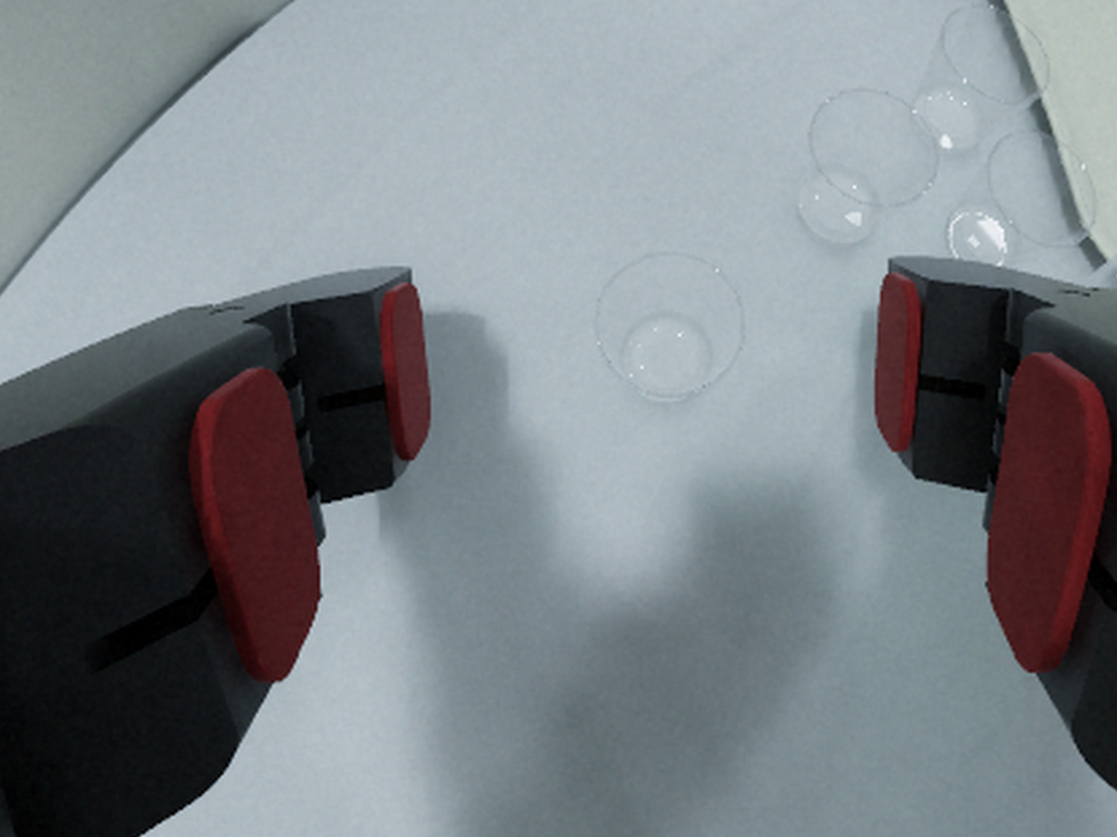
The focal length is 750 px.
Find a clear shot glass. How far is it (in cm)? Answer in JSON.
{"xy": [666, 324], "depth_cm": 19.9}
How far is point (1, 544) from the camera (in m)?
0.044
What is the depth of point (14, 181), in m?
0.187
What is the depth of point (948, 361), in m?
0.126
